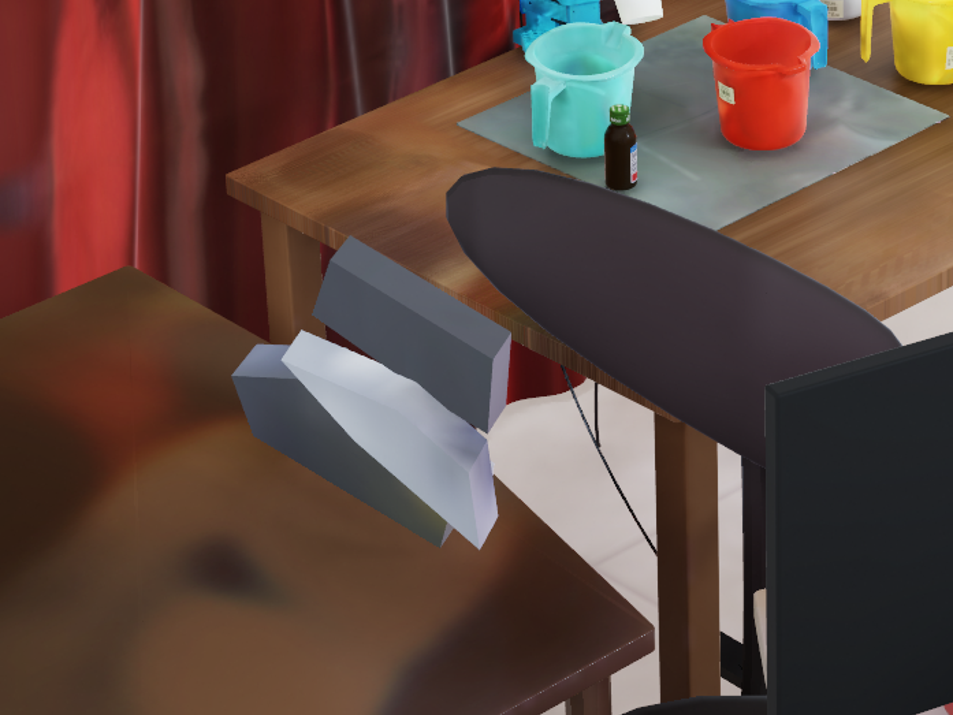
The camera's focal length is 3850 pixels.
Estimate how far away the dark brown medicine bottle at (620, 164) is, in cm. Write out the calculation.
True span ~ 7.6 cm
Opposite edges: (620, 125), (620, 191)
Apparent span = 191 - 125 = 66 px
Distance from the camera = focal length * true span / apparent span = 3850 * 7.6 / 66 = 443.3 cm
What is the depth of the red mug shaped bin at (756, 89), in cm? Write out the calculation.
True span ~ 15.7 cm
Opposite edges: (761, 18), (761, 150)
Apparent span = 150 - 18 = 132 px
Distance from the camera = focal length * true span / apparent span = 3850 * 15.7 / 132 = 457.9 cm
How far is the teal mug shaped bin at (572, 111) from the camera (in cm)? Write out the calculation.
True span ~ 15.6 cm
Opposite edges: (583, 23), (587, 156)
Apparent span = sqrt((587 - 583)**2 + (156 - 23)**2) = 133 px
Distance from the camera = focal length * true span / apparent span = 3850 * 15.6 / 133 = 451.6 cm
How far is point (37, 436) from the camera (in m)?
3.871
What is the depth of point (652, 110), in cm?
442.2
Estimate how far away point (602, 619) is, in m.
3.564
